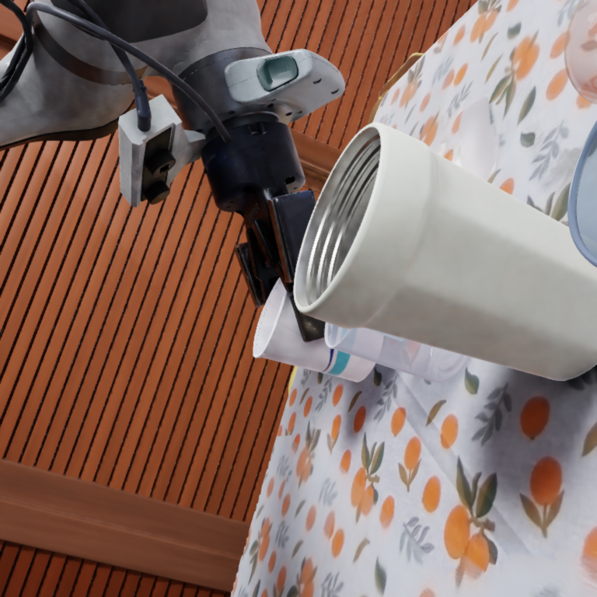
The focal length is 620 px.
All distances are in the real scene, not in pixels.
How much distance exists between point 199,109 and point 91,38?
8.8 centimetres

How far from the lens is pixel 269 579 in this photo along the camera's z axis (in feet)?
1.901

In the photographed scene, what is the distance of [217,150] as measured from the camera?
1.537 feet

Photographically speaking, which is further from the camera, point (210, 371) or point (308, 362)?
point (210, 371)

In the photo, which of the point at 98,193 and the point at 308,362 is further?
the point at 98,193

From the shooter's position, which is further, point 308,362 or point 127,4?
point 308,362

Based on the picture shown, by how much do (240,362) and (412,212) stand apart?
3.134 feet

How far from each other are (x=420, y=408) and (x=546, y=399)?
0.405 feet

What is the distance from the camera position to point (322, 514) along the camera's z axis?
51.4cm

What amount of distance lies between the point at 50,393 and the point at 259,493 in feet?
1.358

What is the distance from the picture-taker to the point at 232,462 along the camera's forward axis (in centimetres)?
114.1

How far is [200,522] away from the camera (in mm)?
1111

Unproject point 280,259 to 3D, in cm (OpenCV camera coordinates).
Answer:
(-1.3, -2.9, 45.7)

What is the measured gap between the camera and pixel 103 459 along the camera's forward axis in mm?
1081

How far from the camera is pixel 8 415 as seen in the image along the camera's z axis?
1044 millimetres

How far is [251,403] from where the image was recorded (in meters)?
1.160

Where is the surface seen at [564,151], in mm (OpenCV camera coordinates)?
(157, -86, 365)

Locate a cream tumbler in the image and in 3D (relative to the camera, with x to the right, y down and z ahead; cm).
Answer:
[507, 307], at (8.6, 0.4, 25.4)
